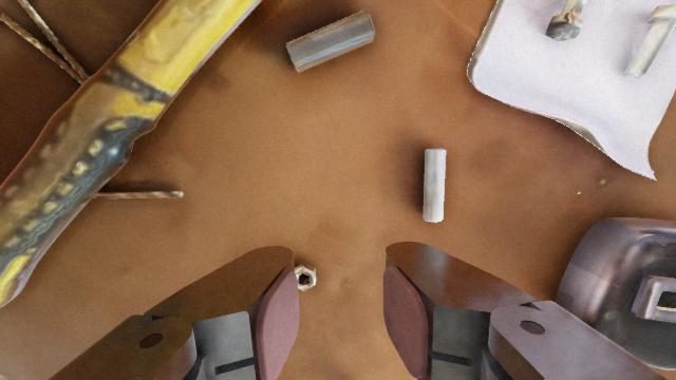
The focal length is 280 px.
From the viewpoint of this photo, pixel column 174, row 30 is 0.121 meters away.
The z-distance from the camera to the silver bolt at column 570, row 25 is 0.128 meters.
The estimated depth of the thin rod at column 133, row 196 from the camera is 0.155 meters.
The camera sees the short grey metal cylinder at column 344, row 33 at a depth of 0.131 meters.
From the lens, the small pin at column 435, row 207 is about 0.148 meters away.
